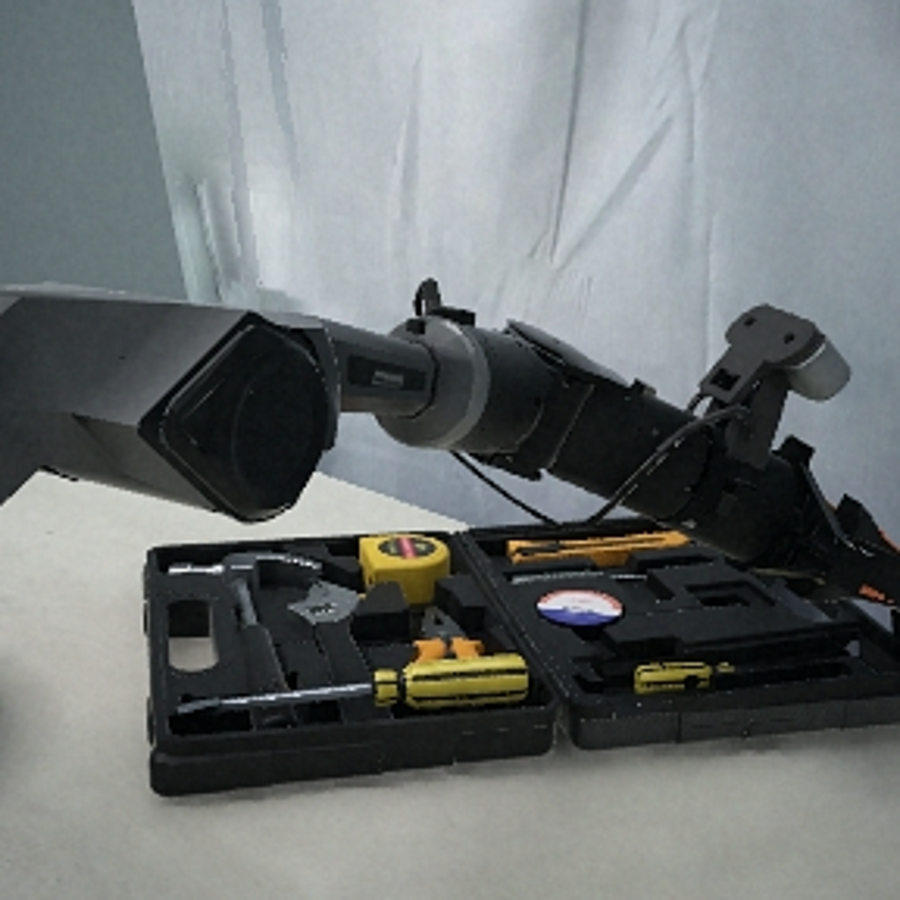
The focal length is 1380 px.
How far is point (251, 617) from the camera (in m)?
0.815
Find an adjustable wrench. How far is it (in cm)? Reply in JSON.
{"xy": [335, 642], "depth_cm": 78.3}
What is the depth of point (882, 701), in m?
0.726
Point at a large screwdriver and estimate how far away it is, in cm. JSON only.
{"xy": [457, 676], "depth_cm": 70.5}
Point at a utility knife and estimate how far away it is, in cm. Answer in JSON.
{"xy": [604, 548], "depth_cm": 91.8}
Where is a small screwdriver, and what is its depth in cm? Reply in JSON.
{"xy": [657, 676], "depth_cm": 74.9}
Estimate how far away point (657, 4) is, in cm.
93.6
